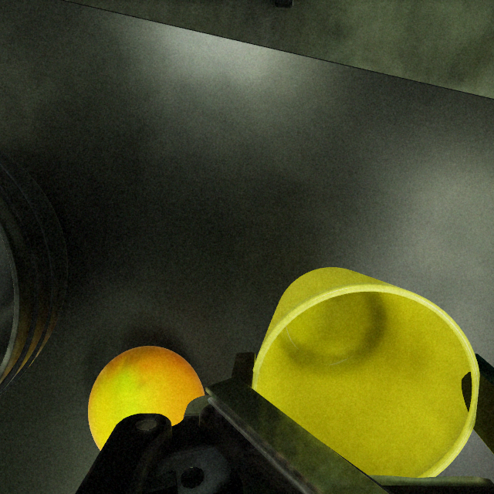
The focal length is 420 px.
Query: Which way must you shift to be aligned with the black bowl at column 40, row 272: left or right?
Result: left
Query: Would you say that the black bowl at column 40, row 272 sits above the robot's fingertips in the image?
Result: yes
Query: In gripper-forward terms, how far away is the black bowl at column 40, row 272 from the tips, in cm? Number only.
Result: 4.2
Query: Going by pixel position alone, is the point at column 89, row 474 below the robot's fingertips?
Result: yes
